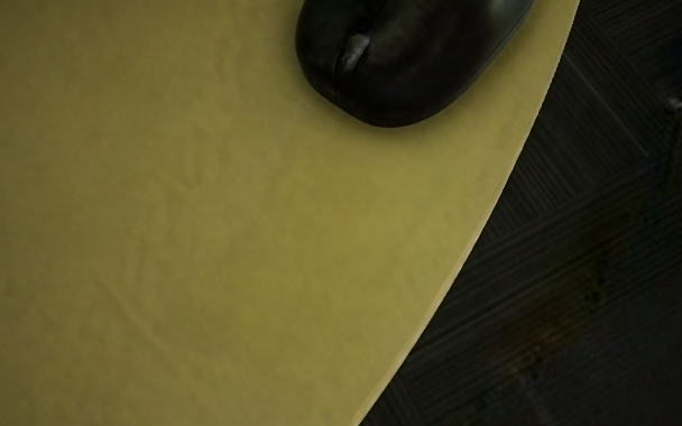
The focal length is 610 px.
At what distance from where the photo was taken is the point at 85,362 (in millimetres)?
174

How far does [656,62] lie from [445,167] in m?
1.015

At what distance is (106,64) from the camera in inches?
8.30

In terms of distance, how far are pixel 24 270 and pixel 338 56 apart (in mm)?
114

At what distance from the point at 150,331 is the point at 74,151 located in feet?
0.218

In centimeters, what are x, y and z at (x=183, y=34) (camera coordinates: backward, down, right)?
(-21.4, -6.2, -5.5)

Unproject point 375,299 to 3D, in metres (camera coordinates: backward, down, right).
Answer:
(-0.176, 0.025, 0.010)

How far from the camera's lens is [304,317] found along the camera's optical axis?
0.175 meters

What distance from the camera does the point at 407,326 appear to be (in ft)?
0.565

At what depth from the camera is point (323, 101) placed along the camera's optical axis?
0.200 m

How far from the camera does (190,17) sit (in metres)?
0.216

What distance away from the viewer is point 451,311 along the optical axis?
900 mm

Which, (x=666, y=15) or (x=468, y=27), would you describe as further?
(x=666, y=15)

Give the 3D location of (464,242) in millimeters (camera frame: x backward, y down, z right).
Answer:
(-180, 9, 37)

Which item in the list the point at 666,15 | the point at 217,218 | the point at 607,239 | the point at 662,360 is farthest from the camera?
the point at 666,15

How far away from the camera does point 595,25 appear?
106.8cm

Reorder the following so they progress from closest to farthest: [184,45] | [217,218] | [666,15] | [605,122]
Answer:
[217,218] → [184,45] → [605,122] → [666,15]

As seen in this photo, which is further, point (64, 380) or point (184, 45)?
point (184, 45)

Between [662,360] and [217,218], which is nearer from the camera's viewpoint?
[217,218]

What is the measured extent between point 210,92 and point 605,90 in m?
0.965

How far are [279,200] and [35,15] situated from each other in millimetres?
117

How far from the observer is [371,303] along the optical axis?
6.90 inches

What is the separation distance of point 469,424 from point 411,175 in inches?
29.01
